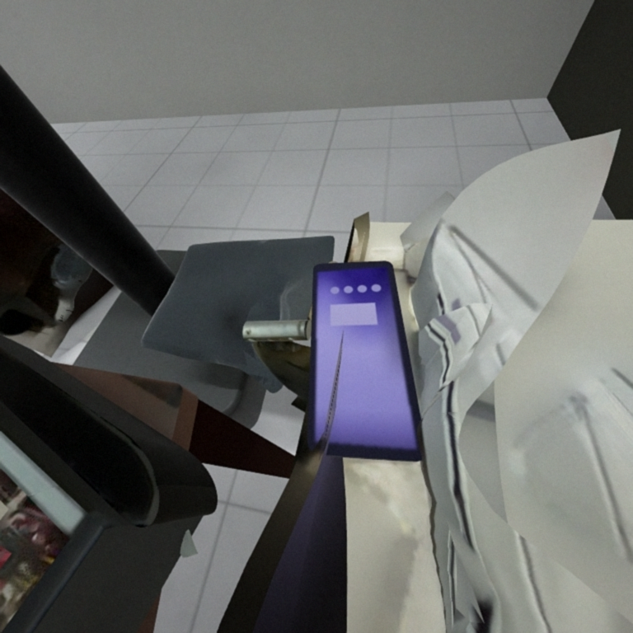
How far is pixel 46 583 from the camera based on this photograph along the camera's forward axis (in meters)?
0.075

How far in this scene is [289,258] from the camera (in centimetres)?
52.8

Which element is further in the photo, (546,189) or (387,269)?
(387,269)

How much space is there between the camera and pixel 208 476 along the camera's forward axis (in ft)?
0.447

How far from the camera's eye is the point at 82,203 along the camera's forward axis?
51.4 cm

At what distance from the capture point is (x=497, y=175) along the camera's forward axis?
0.457 feet

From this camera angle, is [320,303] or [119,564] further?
[320,303]

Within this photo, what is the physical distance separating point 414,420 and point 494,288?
0.096m

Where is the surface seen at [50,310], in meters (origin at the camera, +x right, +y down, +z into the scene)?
(-1.121, -0.026, 1.161)

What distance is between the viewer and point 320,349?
22.0cm

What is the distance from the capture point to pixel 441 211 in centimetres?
25.3

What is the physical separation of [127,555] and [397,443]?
0.473ft

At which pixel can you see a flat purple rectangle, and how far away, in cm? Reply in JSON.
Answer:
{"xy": [390, 391], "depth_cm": 19.6}

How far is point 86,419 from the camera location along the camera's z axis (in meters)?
0.105

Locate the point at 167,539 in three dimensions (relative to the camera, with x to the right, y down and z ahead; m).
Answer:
(-0.060, 0.090, 0.111)

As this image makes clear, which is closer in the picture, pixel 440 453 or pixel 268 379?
pixel 440 453

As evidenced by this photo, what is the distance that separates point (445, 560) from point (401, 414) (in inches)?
3.08

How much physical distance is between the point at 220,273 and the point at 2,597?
530 mm
